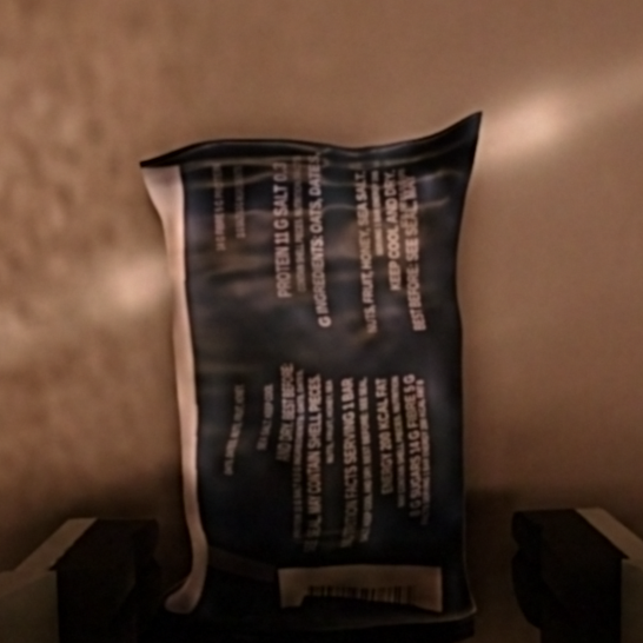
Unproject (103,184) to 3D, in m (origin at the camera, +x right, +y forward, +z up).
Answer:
(-0.047, 0.096, 0.029)

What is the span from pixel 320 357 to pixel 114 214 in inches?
2.13

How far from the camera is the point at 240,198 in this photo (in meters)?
0.083

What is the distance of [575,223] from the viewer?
96 mm

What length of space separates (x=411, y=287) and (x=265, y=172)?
0.034 metres

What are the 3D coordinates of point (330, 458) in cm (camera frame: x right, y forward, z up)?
(0.2, 8.8, -2.6)

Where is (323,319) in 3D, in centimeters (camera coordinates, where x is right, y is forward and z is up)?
(0.0, 8.5, 0.0)

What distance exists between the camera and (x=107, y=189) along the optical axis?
0.096 metres

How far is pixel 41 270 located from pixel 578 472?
0.125 m

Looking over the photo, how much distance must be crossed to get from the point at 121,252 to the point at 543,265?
90mm

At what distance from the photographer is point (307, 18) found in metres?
0.092

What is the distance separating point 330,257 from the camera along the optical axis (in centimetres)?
8.4

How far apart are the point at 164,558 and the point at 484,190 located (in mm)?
107

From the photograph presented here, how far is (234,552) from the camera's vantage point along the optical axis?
8.9cm

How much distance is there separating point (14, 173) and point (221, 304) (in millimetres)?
56

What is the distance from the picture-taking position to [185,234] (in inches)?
3.28

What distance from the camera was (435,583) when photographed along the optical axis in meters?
0.091

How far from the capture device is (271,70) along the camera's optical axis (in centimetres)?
9.3
